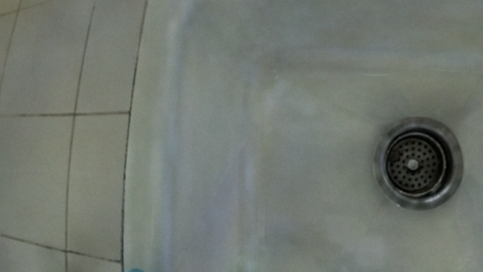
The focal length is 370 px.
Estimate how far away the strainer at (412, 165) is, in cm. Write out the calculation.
Physical span ≈ 6.7 cm
Edge pixels: (412, 138), (412, 188)
Span in the image = 188 − 138 = 50 px
Depth = focal length × physical span / span in the image = 370 × 6.7 / 50 = 49.6 cm
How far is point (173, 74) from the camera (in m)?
0.266
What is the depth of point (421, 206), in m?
0.420
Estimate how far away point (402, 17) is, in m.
0.345
